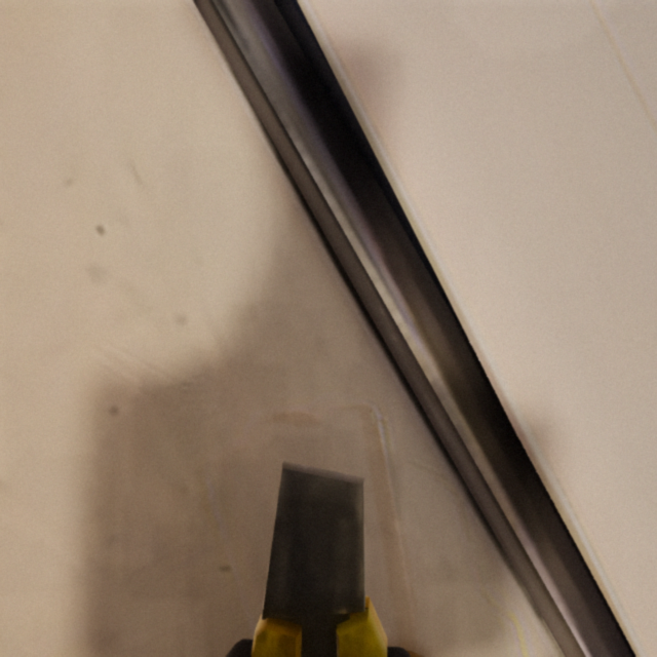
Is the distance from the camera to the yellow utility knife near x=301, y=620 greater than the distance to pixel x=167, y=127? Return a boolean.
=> False
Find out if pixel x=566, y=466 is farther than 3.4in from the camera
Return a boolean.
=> True
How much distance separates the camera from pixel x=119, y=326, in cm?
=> 18.4cm.
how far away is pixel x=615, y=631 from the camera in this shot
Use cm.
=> 18.2cm.
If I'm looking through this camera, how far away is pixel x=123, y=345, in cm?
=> 18.4cm.
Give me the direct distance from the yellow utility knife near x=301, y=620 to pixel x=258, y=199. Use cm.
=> 12.2cm.
